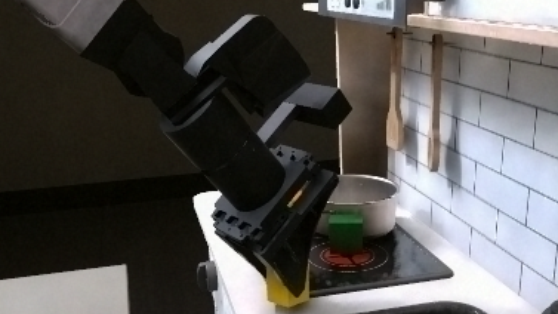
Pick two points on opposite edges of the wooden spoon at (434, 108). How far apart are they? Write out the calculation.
Actual span ≈ 14.9 cm
Edge pixels: (433, 171), (437, 34)
Apparent span = √((437 - 433)² + (171 - 34)²) = 137 px
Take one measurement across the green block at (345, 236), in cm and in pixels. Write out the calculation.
Actual span ≈ 4.4 cm
Edge pixels: (345, 215), (345, 254)
Apparent span = 254 - 215 = 39 px
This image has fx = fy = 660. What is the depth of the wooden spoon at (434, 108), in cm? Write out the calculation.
Distance = focal length × actual span / apparent span = 660 × 14.9 / 137 = 71.8 cm
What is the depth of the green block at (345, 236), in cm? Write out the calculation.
Distance = focal length × actual span / apparent span = 660 × 4.4 / 39 = 74.5 cm
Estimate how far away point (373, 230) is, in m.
0.775
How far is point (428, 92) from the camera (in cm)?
79.5
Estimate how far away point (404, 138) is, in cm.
87.8
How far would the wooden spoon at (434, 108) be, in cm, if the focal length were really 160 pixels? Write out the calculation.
Distance = focal length × actual span / apparent span = 160 × 14.9 / 137 = 17.4 cm
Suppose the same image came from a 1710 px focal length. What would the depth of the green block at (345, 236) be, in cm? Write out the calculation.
Distance = focal length × actual span / apparent span = 1710 × 4.4 / 39 = 192.9 cm
